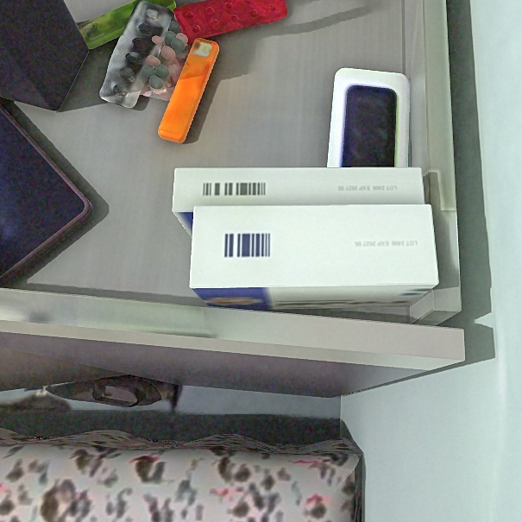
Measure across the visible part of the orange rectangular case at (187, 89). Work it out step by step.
Real span ≈ 1.9 cm
Opposite edges: (176, 85), (201, 95)
Span in the image = √((201 - 176)² + (95 - 85)²) = 27 px
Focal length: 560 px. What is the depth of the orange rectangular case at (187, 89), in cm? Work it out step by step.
Distance from the camera = focal length × real span / span in the image = 560 × 1.9 / 27 = 39.4 cm
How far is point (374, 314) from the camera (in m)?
0.351
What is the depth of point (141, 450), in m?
0.795
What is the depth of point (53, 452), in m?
0.774
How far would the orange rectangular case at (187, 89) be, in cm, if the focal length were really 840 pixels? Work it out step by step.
Distance from the camera = focal length × real span / span in the image = 840 × 1.9 / 27 = 59.1 cm
